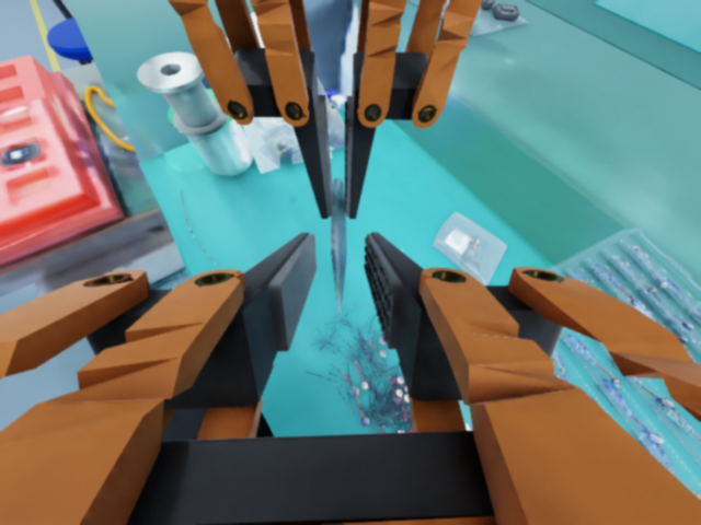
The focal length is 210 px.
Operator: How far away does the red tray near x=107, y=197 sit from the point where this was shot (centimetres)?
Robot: 33.0 centimetres.
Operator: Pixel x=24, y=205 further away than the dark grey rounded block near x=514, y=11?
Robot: Nope.
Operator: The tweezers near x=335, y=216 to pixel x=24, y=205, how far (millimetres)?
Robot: 461 millimetres.
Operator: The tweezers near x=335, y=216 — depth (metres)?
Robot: 0.135 metres.
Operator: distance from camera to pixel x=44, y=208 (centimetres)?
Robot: 28.2 centimetres.
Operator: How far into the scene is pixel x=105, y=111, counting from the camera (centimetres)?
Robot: 46.1 centimetres.
